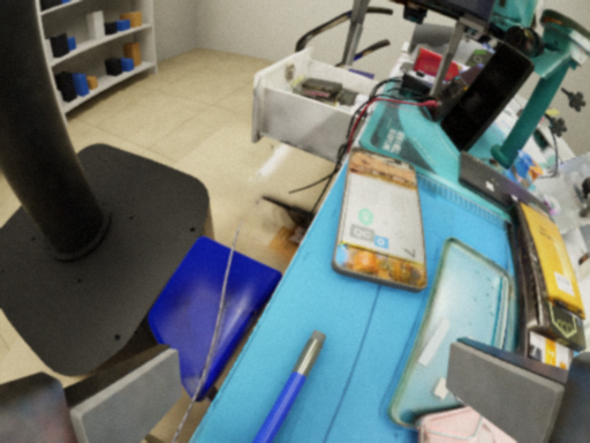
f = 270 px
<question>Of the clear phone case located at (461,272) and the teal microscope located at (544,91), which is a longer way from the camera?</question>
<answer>The teal microscope</answer>
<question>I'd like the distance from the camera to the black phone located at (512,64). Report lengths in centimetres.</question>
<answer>22.6 centimetres</answer>
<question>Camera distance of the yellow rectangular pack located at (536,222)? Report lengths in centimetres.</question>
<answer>21.6 centimetres</answer>
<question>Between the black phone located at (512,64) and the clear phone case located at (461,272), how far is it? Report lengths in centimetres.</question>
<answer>27.9 centimetres</answer>
